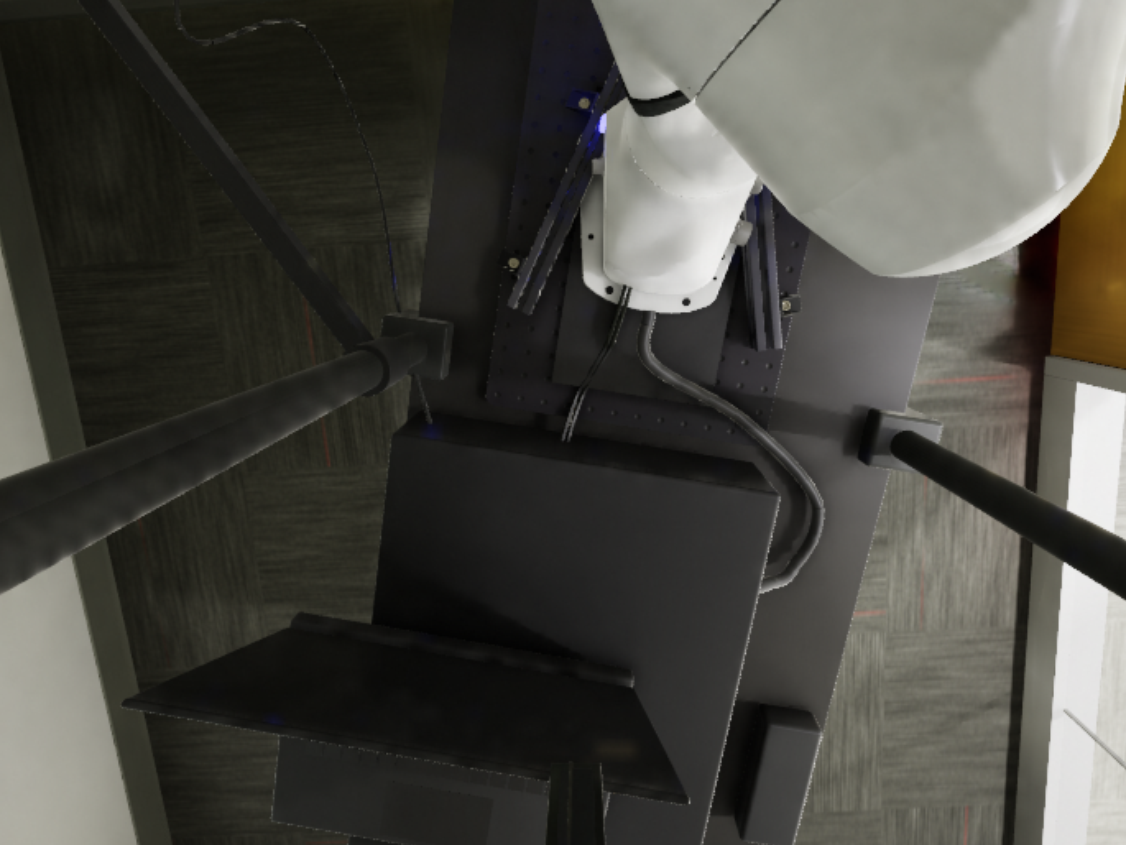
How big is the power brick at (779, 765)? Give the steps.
Physical size ≈ 16.1 cm
Edges: (761, 842), (793, 708)
Size in the image = √((793 − 761)² + (842 − 708)²) = 138 px
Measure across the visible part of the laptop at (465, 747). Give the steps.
Physical size ≈ 33.5 cm
Edges: (143, 691), (682, 785)
Size in the image = √((682 − 143)² + (785 − 691)²) = 547 px
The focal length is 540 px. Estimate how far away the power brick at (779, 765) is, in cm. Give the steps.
Distance from the camera = focal length × physical size ÷ size in the image = 540 × 16.1 ÷ 138 = 63.0 cm
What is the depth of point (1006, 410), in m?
1.484
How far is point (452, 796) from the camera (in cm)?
54.8
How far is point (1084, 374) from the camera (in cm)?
134.7
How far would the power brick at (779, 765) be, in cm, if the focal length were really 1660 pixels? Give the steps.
Distance from the camera = focal length × physical size ÷ size in the image = 1660 × 16.1 ÷ 138 = 193.7 cm
